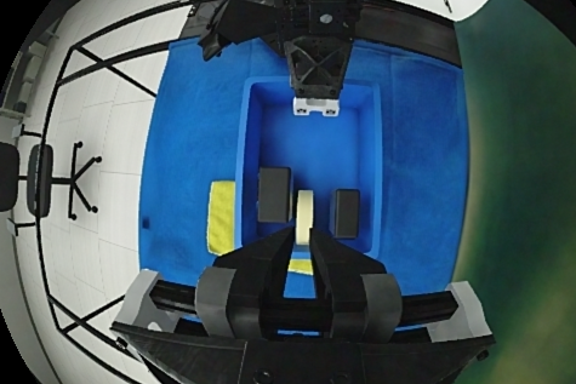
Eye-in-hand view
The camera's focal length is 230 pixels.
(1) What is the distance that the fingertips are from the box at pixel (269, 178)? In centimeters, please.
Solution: About 13.0 cm.
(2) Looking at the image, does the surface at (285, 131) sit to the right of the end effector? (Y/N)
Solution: N
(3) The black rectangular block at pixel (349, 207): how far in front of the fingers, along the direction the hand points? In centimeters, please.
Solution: 10.2 cm in the pointing direction.
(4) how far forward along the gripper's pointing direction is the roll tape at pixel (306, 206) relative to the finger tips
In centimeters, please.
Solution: Still 10.3 cm.
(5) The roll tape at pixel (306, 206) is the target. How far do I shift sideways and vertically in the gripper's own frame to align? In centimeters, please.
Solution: Move 0.1 cm to the right and 3.6 cm down.
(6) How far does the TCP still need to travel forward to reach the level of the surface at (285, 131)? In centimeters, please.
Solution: Roughly 21.3 cm.
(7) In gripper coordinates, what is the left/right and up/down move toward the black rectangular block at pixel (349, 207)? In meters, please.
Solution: To line the gripper up with the black rectangular block at pixel (349, 207) in its own frame, it should move 0.052 m to the right and 0.036 m down.
